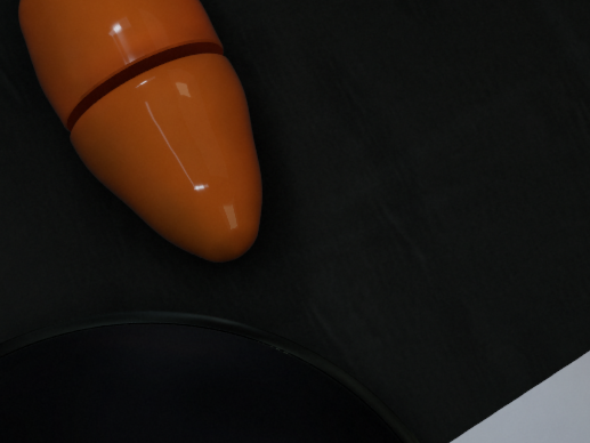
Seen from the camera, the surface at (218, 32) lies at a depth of 60cm.
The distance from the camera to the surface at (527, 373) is 57cm.
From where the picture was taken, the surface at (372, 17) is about 61cm away.
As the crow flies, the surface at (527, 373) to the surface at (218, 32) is 10cm.
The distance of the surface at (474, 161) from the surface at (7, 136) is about 9cm.
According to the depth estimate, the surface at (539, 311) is 57cm from the camera.
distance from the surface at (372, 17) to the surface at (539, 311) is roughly 7cm
